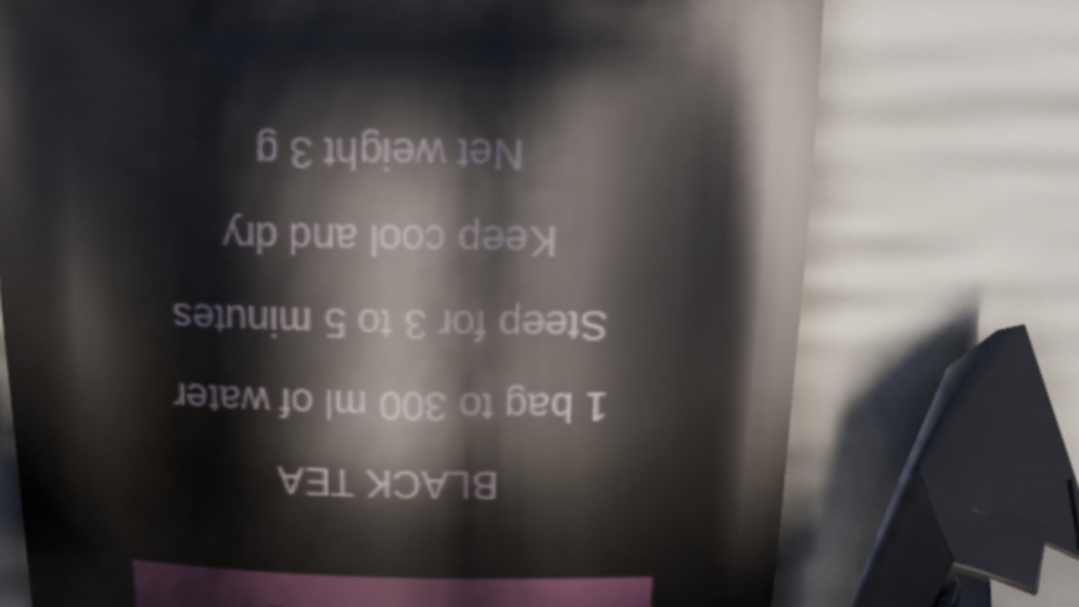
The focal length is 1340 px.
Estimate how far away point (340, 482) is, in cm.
13.4
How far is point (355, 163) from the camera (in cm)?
12.8
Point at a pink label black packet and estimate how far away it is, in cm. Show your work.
Location: (385, 371)
Edge pixels: (10, 387), (794, 378)
Size in the image = √((794 − 10)² + (387 − 378)²) = 784 px
Actual size ≈ 7.9 cm
Depth = focal length × actual size / size in the image = 1340 × 7.9 / 784 = 13.5 cm
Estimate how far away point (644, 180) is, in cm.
12.6
